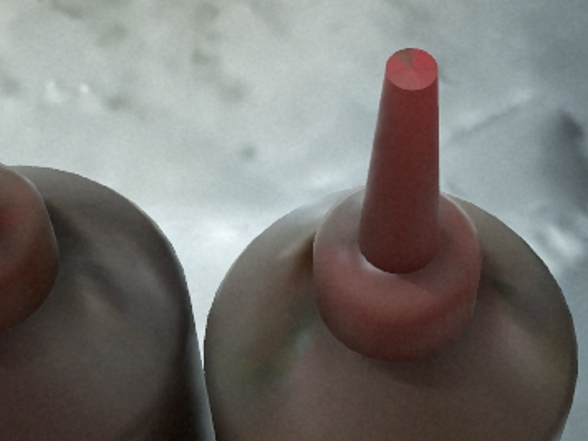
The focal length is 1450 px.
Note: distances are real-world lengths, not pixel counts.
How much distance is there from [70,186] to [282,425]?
0.186ft

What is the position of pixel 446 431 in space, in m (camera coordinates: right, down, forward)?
(0.023, 0.032, 0.218)

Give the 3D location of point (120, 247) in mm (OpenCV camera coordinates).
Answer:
(-28, 4, 238)

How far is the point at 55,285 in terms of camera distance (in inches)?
8.83

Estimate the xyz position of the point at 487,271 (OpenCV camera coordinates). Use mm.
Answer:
(30, 8, 226)

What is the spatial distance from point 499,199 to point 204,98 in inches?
3.46

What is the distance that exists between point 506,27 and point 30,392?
0.777 ft

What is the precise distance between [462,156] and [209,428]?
14.6cm

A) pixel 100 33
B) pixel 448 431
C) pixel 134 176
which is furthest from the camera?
pixel 100 33

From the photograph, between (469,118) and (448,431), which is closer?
(448,431)

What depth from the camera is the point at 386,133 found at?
181 mm

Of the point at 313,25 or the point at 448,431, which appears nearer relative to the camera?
the point at 448,431

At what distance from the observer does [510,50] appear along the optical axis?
16.36 inches

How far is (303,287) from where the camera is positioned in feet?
0.734

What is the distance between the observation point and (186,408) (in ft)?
0.817

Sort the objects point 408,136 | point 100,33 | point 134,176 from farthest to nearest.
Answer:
point 100,33 → point 134,176 → point 408,136

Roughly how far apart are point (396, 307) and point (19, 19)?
9.85 inches

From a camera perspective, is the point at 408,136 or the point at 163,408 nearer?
the point at 408,136

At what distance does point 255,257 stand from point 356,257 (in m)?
0.036

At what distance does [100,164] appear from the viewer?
1.306 feet

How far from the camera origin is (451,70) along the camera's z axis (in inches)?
16.23

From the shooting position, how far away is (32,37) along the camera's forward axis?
0.421 metres

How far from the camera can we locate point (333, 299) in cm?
20.8
